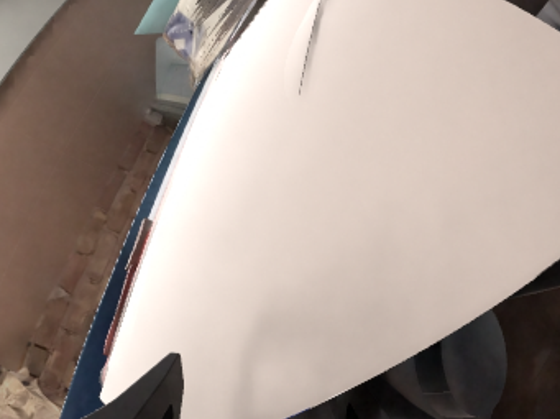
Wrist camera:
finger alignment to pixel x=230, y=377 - Left 1 cm, down 1 cm
